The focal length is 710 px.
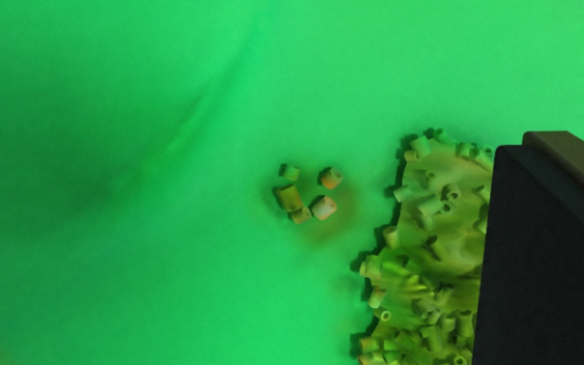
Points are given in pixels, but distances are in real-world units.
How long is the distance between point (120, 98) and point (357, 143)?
0.224 feet

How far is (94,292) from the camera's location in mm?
216

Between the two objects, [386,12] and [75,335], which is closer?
[386,12]

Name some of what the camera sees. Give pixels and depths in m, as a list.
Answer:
- chopped green onions [441,274]: 0.208 m

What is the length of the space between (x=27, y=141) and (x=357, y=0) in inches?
3.94

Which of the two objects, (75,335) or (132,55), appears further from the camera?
(75,335)

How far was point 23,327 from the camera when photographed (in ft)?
0.714

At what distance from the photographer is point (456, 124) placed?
0.207 metres

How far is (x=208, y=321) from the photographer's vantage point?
0.221m

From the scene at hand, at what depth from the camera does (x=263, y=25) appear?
0.643 ft

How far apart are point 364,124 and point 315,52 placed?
2.5cm

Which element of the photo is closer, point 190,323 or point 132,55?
point 132,55

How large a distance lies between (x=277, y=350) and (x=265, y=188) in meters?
0.053

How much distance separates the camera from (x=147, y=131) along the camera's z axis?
0.664 feet

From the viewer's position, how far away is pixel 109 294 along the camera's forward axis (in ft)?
0.709

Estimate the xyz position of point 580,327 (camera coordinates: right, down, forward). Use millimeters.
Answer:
(20, 10, 49)

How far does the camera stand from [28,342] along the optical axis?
219mm

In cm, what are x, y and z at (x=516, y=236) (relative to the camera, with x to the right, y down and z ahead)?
(1.9, 0.5, 6.1)
